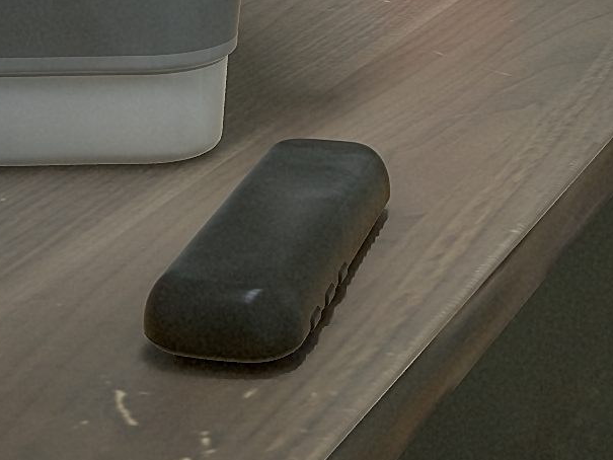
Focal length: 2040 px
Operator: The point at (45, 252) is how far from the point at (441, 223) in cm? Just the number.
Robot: 11.9
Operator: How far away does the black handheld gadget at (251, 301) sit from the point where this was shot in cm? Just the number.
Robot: 50.1
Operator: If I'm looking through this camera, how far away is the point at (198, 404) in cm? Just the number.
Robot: 49.0
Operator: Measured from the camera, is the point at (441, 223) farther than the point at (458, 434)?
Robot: No.
